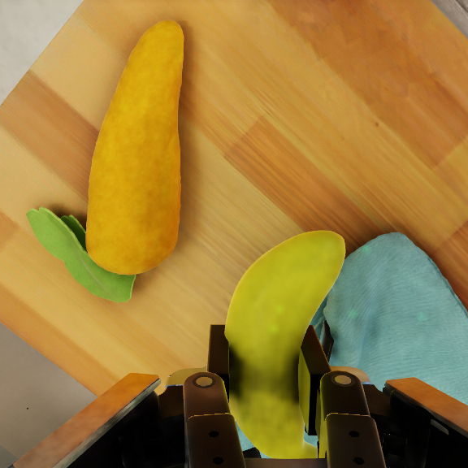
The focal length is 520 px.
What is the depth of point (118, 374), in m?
0.27
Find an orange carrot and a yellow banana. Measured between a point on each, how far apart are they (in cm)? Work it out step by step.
Orange carrot: pixel (152, 69), depth ~ 20.3 cm
Yellow banana: pixel (277, 425), depth ~ 17.7 cm
Offset across the image ~ 13.8 cm
Depth offset = 20.3 - 17.7 = 2.6 cm
Distance = sqrt(offset across the image**2 + depth offset**2) = sqrt(13.8**2 + 2.6**2) = 14.0 cm
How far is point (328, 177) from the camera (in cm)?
24.0
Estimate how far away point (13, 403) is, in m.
0.92
